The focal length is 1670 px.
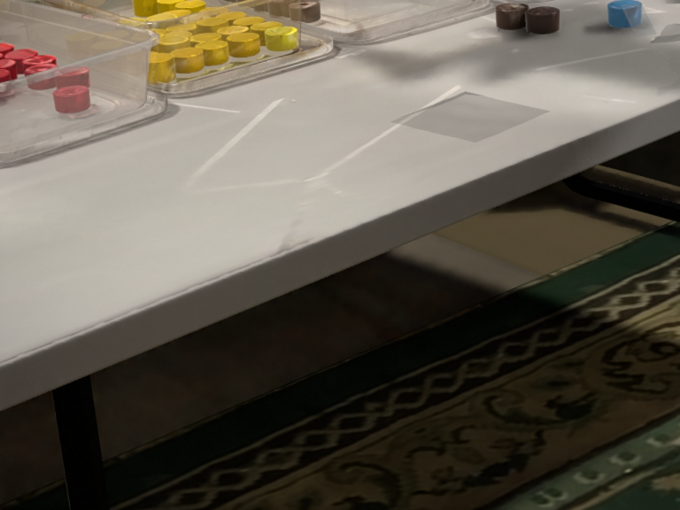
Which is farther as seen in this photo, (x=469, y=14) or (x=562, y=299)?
(x=562, y=299)

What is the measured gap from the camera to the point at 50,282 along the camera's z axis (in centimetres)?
66.9

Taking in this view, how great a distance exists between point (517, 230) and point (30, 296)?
0.94 meters

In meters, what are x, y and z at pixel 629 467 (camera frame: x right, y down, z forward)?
(0.198, 0.146, 1.142)

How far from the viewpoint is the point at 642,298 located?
1391mm

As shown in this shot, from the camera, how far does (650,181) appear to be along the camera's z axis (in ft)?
5.40

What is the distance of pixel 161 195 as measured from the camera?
0.75 m

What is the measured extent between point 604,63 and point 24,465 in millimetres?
556

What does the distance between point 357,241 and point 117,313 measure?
118mm

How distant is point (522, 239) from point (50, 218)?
0.85 metres

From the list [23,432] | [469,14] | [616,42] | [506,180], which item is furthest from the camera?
[23,432]

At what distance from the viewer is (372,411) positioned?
124.4 cm

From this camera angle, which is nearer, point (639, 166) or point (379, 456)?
point (379, 456)

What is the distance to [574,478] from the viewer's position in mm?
1134

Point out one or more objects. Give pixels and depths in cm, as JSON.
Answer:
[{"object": "brown disc", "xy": [538, 23], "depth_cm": 94.4}]

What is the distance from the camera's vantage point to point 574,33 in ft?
3.11

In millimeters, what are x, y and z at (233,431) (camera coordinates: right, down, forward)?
(-79, 130, 1231)

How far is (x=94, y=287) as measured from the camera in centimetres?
66.1
